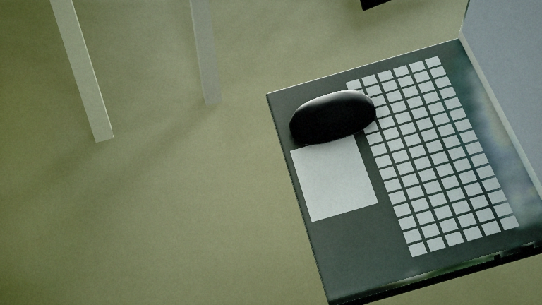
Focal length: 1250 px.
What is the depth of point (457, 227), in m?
1.220
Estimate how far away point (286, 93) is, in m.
1.414
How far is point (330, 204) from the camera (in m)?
1.277
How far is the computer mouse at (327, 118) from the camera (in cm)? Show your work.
True size ≈ 9.4 cm
Edge pixels: (290, 131), (373, 103)
Size in the image = √((373 − 290)² + (131 − 103)²) = 88 px
Distance from the camera = focal length × true size / size in the image = 1250 × 9.4 / 88 = 133.5 cm
